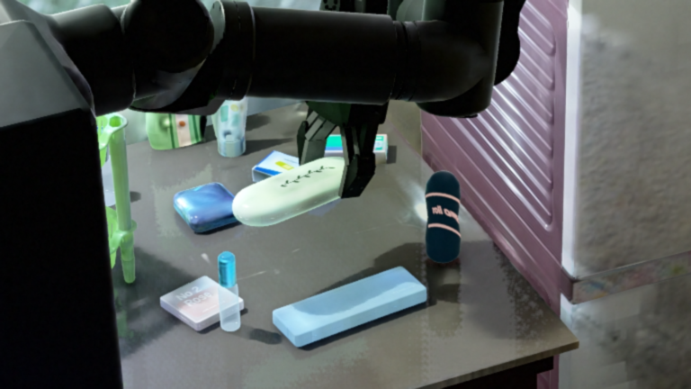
depth of the pale pink square box @ (198, 314)
Report lengths in metres. Answer in a sentence.
Answer: From the viewpoint of this photo, the pale pink square box @ (198, 314) is 2.86 meters away.
How far back from the lens is the shiny blue block @ (211, 211), in metres? Answer in a sentence.
Answer: The picture puts the shiny blue block @ (211, 211) at a depth of 3.02 meters.
Does the spot at pixel (203, 20) fall at a range of less than 4.8 meters from the camera? Return a boolean.
Answer: True
What's the straight distance from the shiny blue block @ (211, 211) over to the spot at pixel (588, 300), in metres? Answer in a sentence.
Answer: The 3D distance between the shiny blue block @ (211, 211) and the spot at pixel (588, 300) comes to 0.45 meters.
What's the distance to the blue rectangular block @ (334, 311) from the camera position, in metres? Answer in a sentence.
Answer: In camera coordinates, the blue rectangular block @ (334, 311) has a depth of 2.85 meters.
For this image, determine the depth of the blue capped bottle @ (228, 317). Report lengths in metres. Answer in a sentence.
Answer: The camera sees the blue capped bottle @ (228, 317) at a depth of 2.84 meters.
Looking at this photo, what's the depth of the spot at pixel (352, 139), in metres? Answer in a sentence.
Answer: The spot at pixel (352, 139) sits 2.85 meters from the camera.
